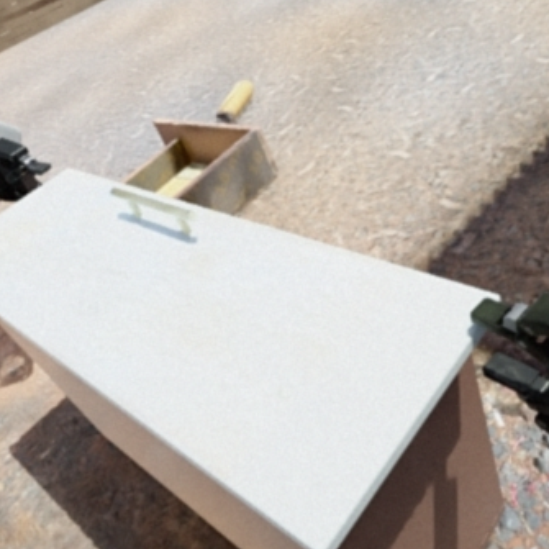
Query: Depth of the spot at x=74, y=194 from the viewer in inches?
Result: 32.1 in
Query: Compute the norm of the vector from the spot at x=272, y=169 to the spot at x=308, y=425. In inches, please.
Result: 42.8 in
Query: camera to the spot at x=289, y=356 distance pls
In inches, please.
Result: 17.9 in
Query: Give me the range from the camera to the spot at x=272, y=169. In inches, please.
Result: 56.2 in
Query: Which has more distance from the camera: the spot at x=231, y=372 or the spot at x=308, y=425?
Result: the spot at x=231, y=372
